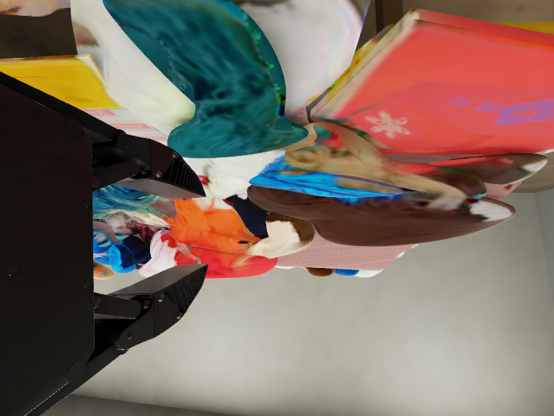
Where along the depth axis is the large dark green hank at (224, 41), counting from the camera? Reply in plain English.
The distance between the lens and the large dark green hank at (224, 41) is 160 mm.

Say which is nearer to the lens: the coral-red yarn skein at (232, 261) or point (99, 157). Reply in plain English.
Comparing the coral-red yarn skein at (232, 261) and point (99, 157), the smaller distance from the camera belongs to point (99, 157).

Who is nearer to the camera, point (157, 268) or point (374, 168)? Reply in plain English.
Comparing point (157, 268) and point (374, 168), the smaller distance from the camera belongs to point (374, 168).

